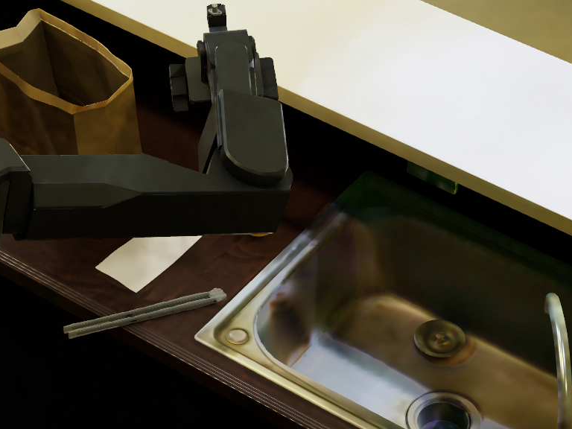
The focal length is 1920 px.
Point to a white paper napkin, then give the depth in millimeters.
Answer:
[129,268], 2849 millimeters

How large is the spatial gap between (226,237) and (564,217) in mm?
557

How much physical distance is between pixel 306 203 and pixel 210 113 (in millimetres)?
602

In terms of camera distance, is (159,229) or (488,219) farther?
(488,219)

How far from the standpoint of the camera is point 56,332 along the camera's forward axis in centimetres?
296.8

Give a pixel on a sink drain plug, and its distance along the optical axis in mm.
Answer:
(434,334), 2990 mm

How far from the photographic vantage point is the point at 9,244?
289.2 centimetres

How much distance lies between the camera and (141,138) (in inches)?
120.84

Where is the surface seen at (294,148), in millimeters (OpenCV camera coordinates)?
(14, -105, 3052)

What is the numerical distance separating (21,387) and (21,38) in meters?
0.608

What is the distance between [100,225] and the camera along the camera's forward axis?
2.186 meters

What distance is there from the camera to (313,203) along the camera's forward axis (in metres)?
2.958

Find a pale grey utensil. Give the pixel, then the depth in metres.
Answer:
(159,309), 2.790 metres

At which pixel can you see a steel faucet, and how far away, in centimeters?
(551,302), 249.1 centimeters

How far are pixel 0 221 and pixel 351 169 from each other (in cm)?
98.6

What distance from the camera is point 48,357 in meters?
3.028

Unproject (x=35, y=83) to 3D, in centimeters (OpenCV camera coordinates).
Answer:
(-38.3, -20.0, 294.9)

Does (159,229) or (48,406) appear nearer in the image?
(159,229)

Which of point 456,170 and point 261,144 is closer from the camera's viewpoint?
point 261,144

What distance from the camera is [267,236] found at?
290.5 centimetres

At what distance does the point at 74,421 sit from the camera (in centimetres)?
309.6
